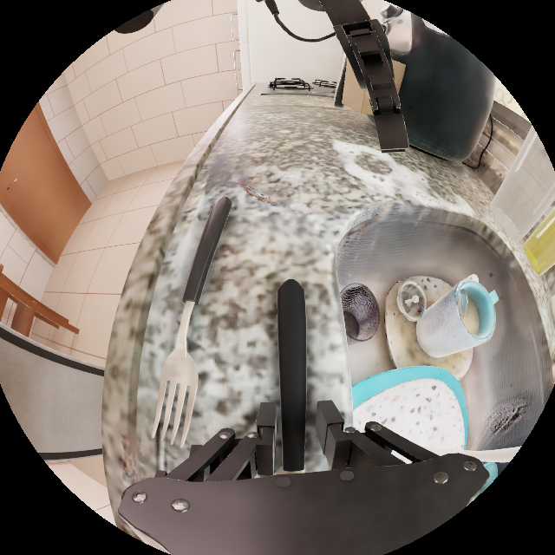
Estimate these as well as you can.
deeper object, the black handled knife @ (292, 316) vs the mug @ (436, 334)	The mug.
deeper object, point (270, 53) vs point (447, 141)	Point (270, 53).
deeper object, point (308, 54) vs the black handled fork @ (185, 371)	Point (308, 54).
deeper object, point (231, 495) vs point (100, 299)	Point (100, 299).
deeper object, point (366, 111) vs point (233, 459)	Point (366, 111).
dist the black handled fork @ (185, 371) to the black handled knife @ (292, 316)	2.7 in.
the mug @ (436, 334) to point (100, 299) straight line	67.7 in.
